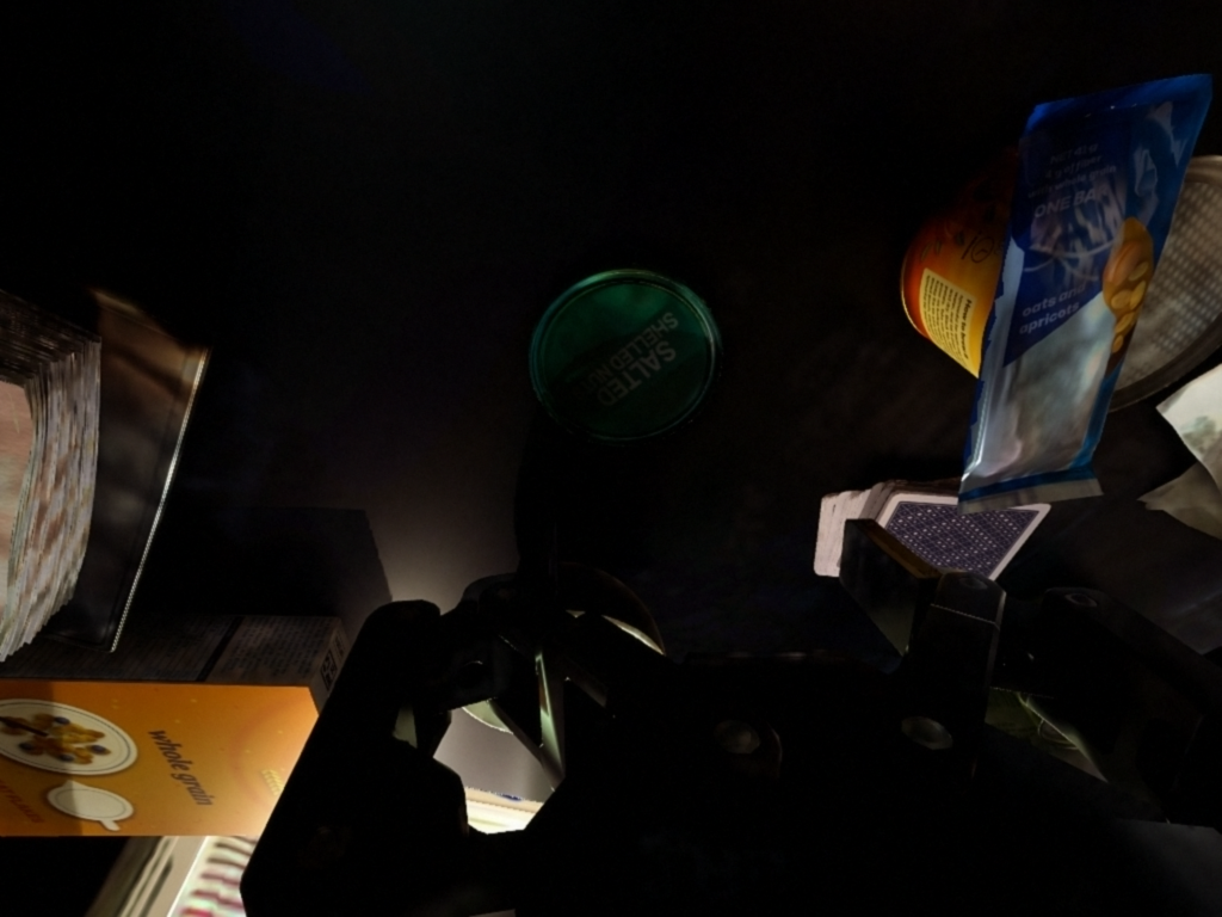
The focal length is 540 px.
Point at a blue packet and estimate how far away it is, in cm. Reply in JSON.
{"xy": [1069, 296], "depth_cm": 15.6}
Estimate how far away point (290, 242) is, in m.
0.212
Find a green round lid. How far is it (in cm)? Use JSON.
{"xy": [628, 383], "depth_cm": 24.7}
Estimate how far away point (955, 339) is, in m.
0.199
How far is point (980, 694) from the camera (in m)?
0.078
